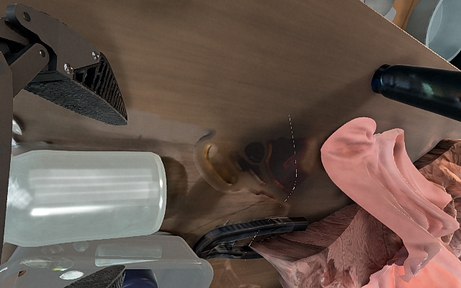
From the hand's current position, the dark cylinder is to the right.
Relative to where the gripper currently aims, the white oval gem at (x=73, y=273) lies 7.9cm left and 7.6cm down.
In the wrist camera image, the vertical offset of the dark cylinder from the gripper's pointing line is 10.9cm up.
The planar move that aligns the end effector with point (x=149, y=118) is 0.1cm right and 6.2cm up.
